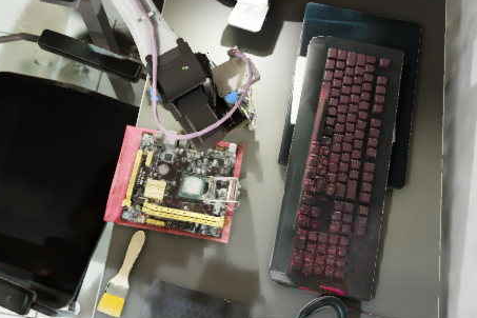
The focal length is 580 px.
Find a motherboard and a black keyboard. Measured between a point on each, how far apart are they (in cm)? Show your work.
Motherboard: pixel (152, 172), depth ≈ 109.4 cm
Black keyboard: pixel (320, 223), depth ≈ 104.7 cm
Difference in the image plane ≈ 32.7 cm
Depth difference = 109.4 - 104.7 = 4.7 cm
Distance = √(difference in the image plane² + depth difference²) = √(32.7² + 4.7²) = 33.0 cm
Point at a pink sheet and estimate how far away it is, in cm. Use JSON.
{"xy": [131, 141], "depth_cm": 111.6}
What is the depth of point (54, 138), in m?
1.459
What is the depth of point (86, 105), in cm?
149.4
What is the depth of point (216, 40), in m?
1.207
